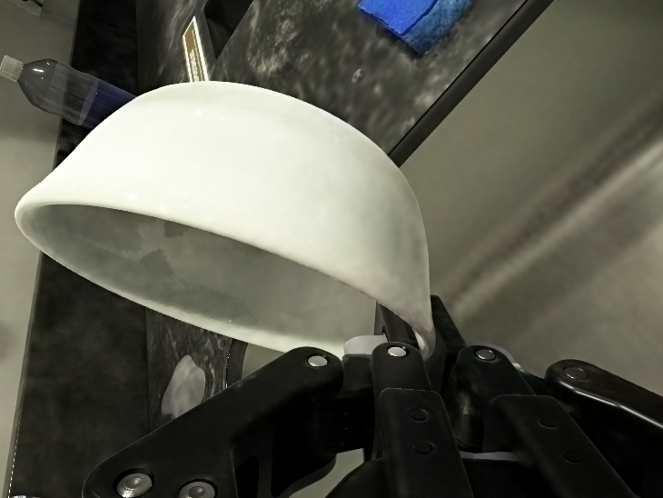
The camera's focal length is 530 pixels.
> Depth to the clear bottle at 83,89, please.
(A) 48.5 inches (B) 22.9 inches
(B)
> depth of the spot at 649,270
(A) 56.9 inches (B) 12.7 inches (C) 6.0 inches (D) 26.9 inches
(B)
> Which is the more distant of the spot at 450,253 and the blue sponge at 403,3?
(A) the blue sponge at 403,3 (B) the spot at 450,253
(B)
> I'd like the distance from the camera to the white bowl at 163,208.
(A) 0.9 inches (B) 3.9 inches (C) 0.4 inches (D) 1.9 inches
(B)
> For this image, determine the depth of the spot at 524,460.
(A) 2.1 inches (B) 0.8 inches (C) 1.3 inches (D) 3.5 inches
(D)
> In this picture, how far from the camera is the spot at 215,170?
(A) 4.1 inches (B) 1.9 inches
(A)
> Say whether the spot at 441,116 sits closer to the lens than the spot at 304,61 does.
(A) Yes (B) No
(A)
